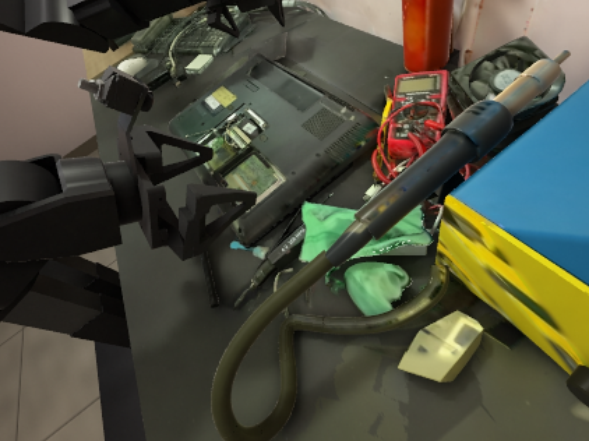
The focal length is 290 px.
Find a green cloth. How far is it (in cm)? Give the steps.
Position in the image: (371, 278)
Edges: (347, 294), (411, 278)
Span in the image = √((411 − 347)² + (294 − 278)²) = 66 px
Actual span ≈ 6.8 cm
Distance from the camera = focal length × actual span / span in the image = 290 × 6.8 / 66 = 29.9 cm
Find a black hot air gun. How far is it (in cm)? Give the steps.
Position in the image: (486, 117)
Edges: (331, 262), (566, 50)
Span in the image = √((566 − 331)² + (262 − 50)²) = 316 px
Actual span ≈ 26.1 cm
Distance from the camera = focal length × actual span / span in the image = 290 × 26.1 / 316 = 24.0 cm
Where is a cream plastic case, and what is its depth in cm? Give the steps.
Position in the image: (433, 350)
Edges: (422, 376), (465, 314)
Span in the image = √((465 − 422)² + (376 − 314)²) = 75 px
Actual span ≈ 6.6 cm
Distance from the camera = focal length × actual span / span in the image = 290 × 6.6 / 75 = 25.5 cm
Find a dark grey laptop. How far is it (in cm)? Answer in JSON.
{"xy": [282, 161], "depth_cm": 41.0}
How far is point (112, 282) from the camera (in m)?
0.695
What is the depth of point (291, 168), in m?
0.398
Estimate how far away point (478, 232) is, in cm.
19.6
